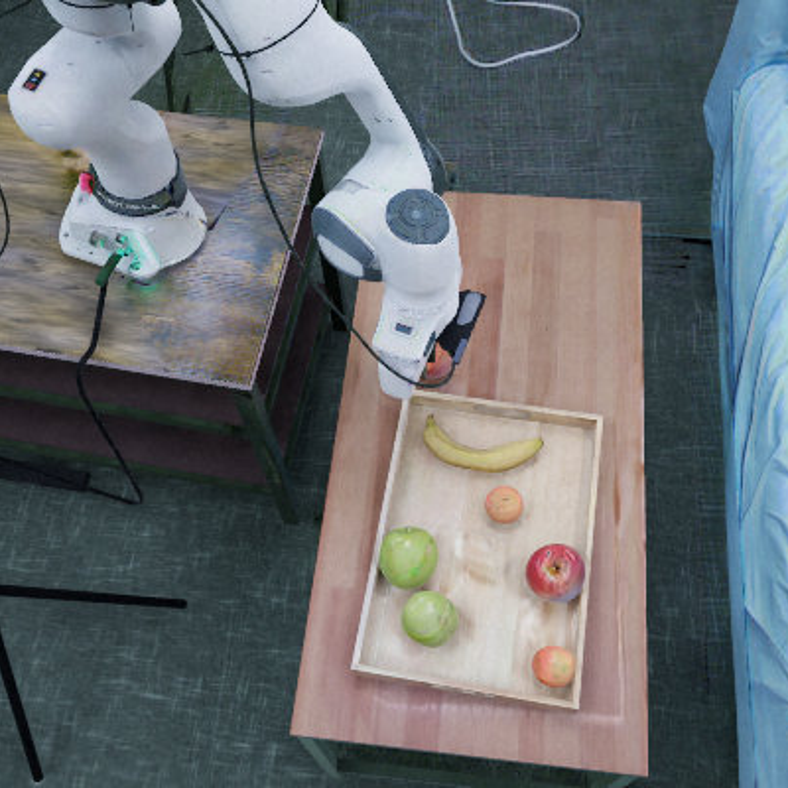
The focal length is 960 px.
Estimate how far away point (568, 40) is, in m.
2.445
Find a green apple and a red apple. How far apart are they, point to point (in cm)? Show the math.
Green apple: at (408, 556), depth ~ 124.6 cm
Red apple: at (554, 566), depth ~ 124.0 cm
Gap across the image ~ 18.9 cm
Depth gap = 124.6 - 124.0 = 0.6 cm
Total distance = sqrt(gap across the image**2 + depth gap**2) = sqrt(18.9**2 + 0.6**2) = 18.9 cm
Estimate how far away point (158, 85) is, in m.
2.468
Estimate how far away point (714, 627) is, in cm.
173.7
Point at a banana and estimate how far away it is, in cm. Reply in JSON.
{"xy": [501, 461], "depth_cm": 135.3}
